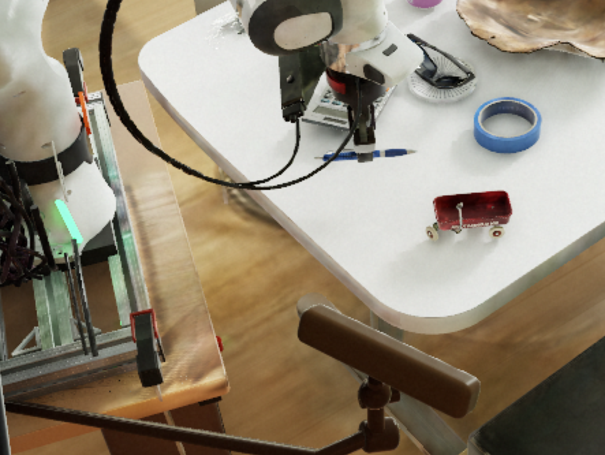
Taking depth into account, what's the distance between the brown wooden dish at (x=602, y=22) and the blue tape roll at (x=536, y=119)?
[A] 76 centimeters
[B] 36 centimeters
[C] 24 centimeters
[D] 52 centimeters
C
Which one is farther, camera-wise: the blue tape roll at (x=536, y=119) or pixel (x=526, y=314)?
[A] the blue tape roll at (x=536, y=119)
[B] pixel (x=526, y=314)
B
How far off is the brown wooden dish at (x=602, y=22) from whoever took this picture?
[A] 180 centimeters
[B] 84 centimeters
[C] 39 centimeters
A
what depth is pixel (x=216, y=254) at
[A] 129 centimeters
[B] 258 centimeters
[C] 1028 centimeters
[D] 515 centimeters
B
